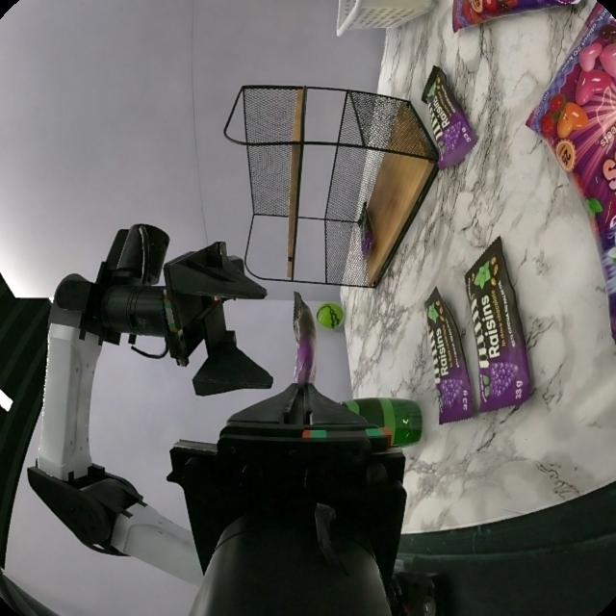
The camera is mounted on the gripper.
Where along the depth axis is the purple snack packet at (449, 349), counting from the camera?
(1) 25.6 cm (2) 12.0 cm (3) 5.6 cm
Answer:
(1)
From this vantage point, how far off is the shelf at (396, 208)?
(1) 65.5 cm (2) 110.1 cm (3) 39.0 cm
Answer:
(3)
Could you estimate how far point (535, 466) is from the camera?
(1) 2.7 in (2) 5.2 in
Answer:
(2)
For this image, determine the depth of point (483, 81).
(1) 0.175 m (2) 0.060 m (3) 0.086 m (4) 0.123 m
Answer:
(1)
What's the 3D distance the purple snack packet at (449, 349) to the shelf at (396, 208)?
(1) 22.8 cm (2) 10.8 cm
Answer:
(1)
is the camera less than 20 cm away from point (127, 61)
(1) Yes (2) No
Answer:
(2)
